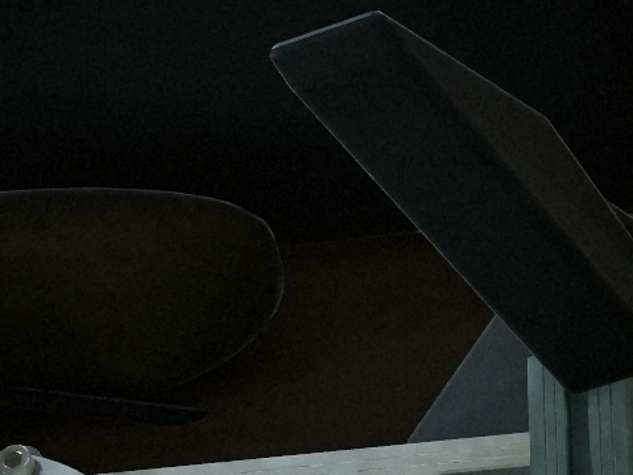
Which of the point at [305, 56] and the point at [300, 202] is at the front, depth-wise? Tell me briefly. The point at [305, 56] is the nearer one.
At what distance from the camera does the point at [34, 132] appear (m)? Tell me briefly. Approximately 1.041m.
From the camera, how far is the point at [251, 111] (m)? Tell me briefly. The point at [251, 111] sits about 1.027m away.
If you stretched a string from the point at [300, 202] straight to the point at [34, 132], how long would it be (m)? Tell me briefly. Somewhere around 0.106m.
